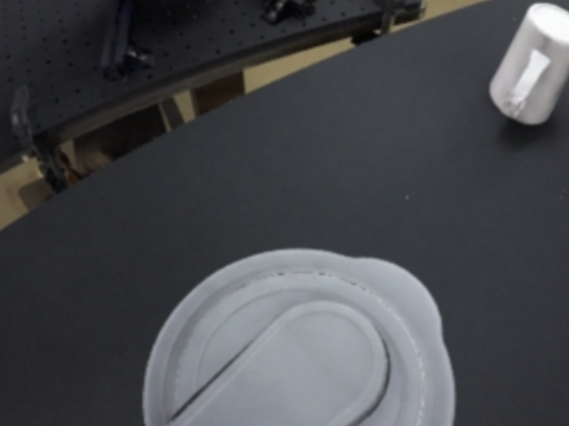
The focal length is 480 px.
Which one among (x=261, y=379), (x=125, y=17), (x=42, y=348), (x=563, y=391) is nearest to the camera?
(x=261, y=379)

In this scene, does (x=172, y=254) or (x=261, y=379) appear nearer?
(x=261, y=379)

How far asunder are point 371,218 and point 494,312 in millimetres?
147

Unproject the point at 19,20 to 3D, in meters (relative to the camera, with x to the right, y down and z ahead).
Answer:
(-0.421, -0.317, 0.655)

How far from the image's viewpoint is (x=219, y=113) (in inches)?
20.87

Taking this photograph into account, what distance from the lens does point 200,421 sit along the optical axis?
113 millimetres

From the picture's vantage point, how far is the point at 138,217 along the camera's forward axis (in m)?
0.47

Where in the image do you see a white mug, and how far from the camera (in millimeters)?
[541, 52], 438 millimeters

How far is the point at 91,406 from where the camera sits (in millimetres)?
374

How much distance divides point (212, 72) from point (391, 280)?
51.2 cm

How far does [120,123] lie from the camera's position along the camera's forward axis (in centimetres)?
101.1

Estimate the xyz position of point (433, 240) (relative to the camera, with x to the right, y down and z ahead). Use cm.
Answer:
(14.3, 2.5, 44.6)

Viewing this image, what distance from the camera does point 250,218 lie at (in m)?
0.46

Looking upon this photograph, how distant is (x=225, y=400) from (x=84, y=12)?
0.70 m

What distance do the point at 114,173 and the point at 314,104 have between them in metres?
0.23

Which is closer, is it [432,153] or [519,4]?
[432,153]

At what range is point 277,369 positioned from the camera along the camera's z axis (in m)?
0.12

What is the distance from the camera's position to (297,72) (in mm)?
559
